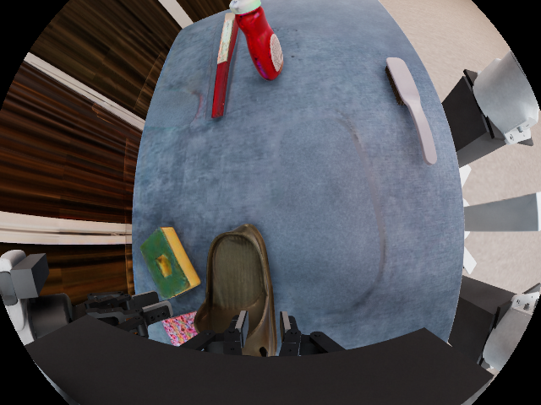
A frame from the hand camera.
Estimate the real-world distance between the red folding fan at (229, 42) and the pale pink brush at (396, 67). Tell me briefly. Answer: Roughly 353 millimetres in a straight line.
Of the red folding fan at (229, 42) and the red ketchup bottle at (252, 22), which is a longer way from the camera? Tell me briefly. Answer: The red folding fan is deeper.
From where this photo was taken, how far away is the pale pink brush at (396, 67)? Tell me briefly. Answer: It's about 228 millimetres away.
